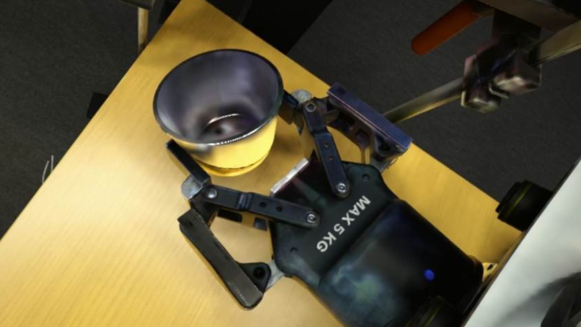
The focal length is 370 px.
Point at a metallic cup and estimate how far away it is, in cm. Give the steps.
Pixel: (242, 92)
Edges: (181, 62), (270, 146)
Size in the image = √((270 − 181)² + (146 − 62)²) = 122 px
Actual size ≈ 8.1 cm
Depth = focal length × actual size ÷ size in the image = 370 × 8.1 ÷ 122 = 24.6 cm
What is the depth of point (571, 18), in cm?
22.1
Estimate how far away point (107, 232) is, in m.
0.29
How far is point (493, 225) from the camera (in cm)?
38.9
